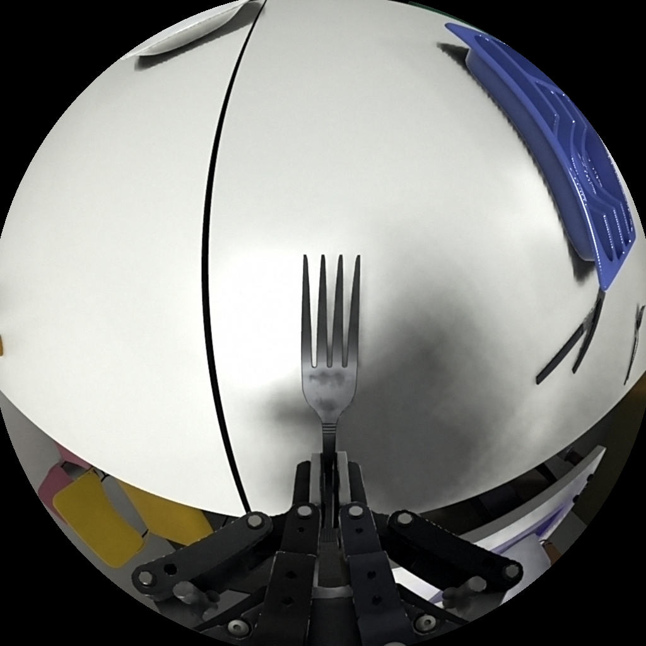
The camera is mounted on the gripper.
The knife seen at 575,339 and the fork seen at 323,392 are 11.3 inches apart.
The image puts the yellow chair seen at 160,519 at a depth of 20.8 inches.
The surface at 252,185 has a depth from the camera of 5.1 inches.
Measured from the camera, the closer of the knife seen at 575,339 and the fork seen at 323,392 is the fork.
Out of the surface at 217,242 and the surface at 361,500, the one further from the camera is the surface at 217,242.
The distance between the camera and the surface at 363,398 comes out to 5.9 inches.
